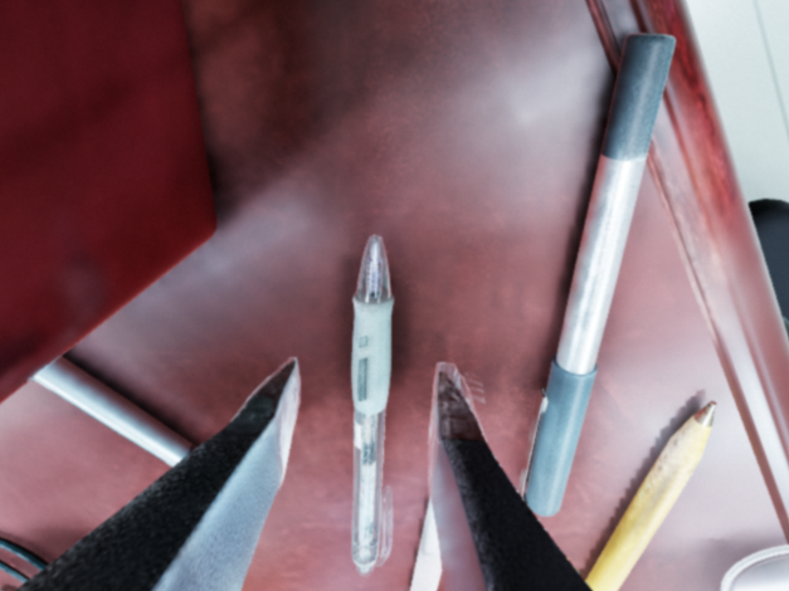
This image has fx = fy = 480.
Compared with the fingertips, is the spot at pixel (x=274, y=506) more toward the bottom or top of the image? The spot at pixel (x=274, y=506) is closer to the bottom edge than the fingertips.
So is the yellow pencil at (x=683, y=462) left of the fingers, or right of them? The answer is right.
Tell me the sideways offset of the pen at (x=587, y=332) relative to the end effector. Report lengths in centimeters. From here, 5.2 cm right.
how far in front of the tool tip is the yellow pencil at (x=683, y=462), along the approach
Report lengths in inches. Approximately 0.4 in.
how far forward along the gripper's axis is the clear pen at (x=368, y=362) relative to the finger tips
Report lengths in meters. Around 0.020 m forward.
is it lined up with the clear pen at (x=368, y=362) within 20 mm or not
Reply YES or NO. YES
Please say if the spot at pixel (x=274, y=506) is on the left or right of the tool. I'm going with left.
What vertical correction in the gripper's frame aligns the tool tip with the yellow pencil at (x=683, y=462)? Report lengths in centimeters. Move the gripper 3.5 cm down.
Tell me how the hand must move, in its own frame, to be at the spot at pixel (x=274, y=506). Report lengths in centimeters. It's 4.3 cm left, 9.4 cm down and 3.2 cm forward.
